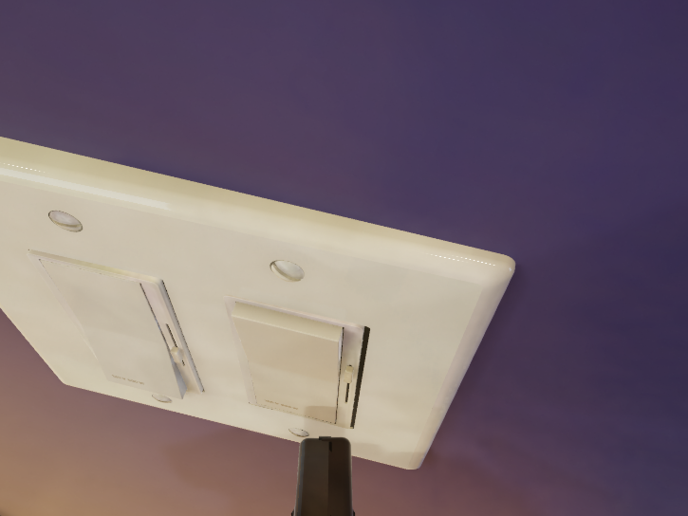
depth of the white light switch at pixel (429,304)
Answer in a sentence.
The z-distance from the camera to the white light switch at pixel (429,304) is 12.5 centimetres.
What's the camera depth reading for the light switch paddle at pixel (130,352)? Answer in a sentence.
The estimated depth of the light switch paddle at pixel (130,352) from the camera is 17.8 centimetres.
I want the depth gap: how far behind the surface at (641,86) is the surface at (625,250)? Answer in a sentence.
Subtracting the depth of the surface at (641,86) from that of the surface at (625,250) gives 2.5 centimetres.
What's the camera depth reading for the surface at (672,211)? Answer in a sentence.
The surface at (672,211) sits 9.5 centimetres from the camera.
Farther one, the surface at (271,414) or the surface at (582,92)? Answer in a sentence.
As for the surface at (271,414) and the surface at (582,92), the farther away is the surface at (271,414).
